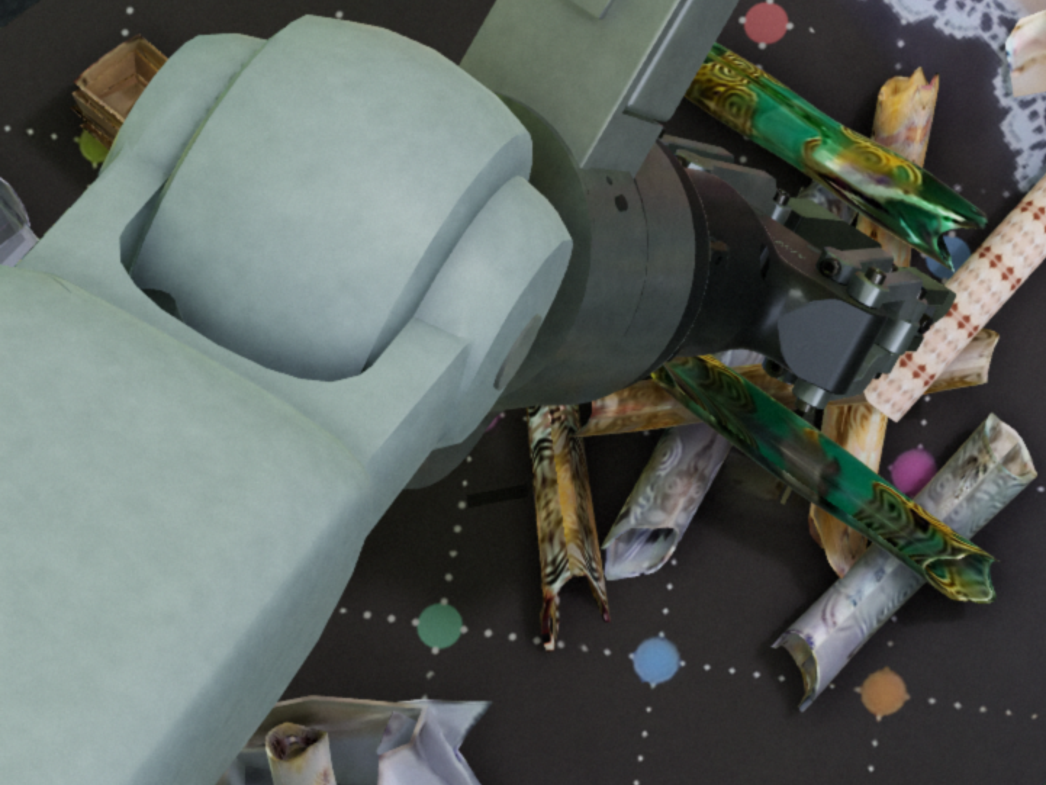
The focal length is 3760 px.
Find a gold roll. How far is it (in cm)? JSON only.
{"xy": [550, 465], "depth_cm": 114.6}
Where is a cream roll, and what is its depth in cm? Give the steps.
Location: (907, 380)
Edges: (964, 262), (1006, 300)
Span in the image = sqrt((1006 - 964)^2 + (300 - 262)^2) = 57 px
True span: about 1.7 cm
Depth = focal length * true span / span in the image = 3760 * 1.7 / 57 = 112.1 cm
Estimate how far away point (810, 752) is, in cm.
113.0
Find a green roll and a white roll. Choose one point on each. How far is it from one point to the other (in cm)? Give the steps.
Green roll: pixel (821, 138), depth: about 114.9 cm
White roll: pixel (646, 525), depth: about 113.8 cm
Offset in the image plane: about 12.9 cm
Depth offset = 114.9 - 113.8 = 1.1 cm
Distance = sqrt(offset in the image plane^2 + depth offset^2) = sqrt(12.9^2 + 1.1^2) = 12.9 cm
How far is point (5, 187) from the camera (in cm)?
110.9
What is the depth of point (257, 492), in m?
0.73
